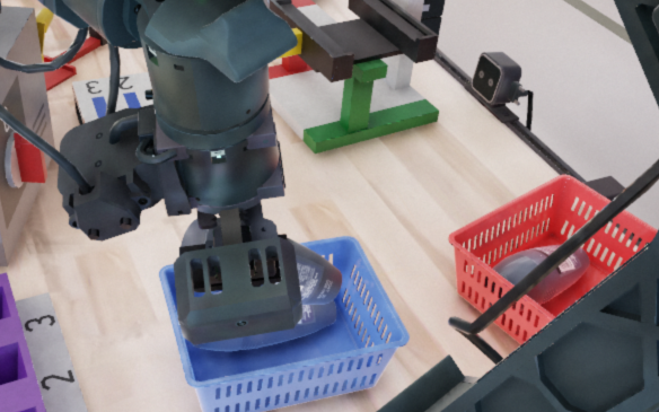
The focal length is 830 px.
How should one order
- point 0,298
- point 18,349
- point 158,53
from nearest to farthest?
point 158,53 → point 18,349 → point 0,298

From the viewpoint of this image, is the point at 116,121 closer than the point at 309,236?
Yes

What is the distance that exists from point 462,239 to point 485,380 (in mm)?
362

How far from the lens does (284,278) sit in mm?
401

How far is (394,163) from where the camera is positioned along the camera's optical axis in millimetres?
822

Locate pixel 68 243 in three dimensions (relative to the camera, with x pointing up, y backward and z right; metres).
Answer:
(-0.031, -0.692, -0.221)

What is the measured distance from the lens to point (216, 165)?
405mm

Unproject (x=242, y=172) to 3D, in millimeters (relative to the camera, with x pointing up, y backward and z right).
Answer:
(17, -415, -44)

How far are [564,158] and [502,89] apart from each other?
1.53 meters

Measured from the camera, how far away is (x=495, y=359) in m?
0.46

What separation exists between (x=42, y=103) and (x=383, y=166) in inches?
12.82

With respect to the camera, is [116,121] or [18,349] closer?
[116,121]

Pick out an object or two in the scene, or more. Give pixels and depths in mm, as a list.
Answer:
- red basket [475,281]: 650 mm

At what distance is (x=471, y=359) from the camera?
632 mm

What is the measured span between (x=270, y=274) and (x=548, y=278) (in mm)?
295

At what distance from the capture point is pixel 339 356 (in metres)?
0.54

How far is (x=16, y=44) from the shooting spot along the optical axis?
0.65 metres

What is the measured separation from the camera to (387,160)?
2.703ft
